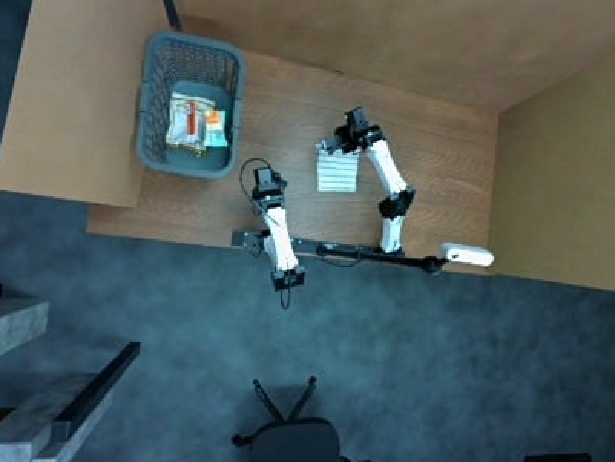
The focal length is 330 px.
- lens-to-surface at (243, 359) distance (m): 2.07
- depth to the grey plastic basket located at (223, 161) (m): 1.32
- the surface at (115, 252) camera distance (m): 1.93
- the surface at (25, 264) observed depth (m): 1.83
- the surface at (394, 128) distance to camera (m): 1.51
